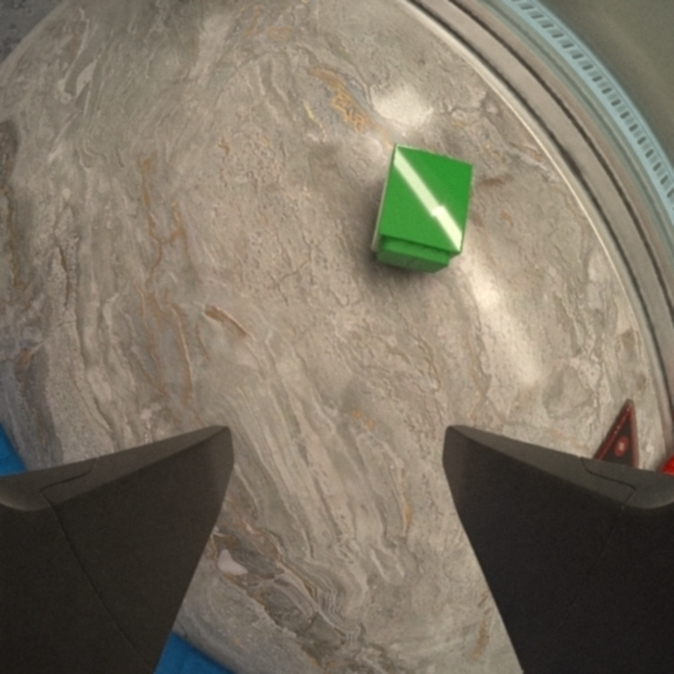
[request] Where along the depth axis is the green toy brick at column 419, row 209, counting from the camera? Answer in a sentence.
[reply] That's 110 mm.
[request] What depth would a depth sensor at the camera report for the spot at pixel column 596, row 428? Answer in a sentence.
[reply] It's roughly 147 mm from the lens.
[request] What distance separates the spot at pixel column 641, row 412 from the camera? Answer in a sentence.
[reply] The spot at pixel column 641, row 412 sits about 145 mm away.
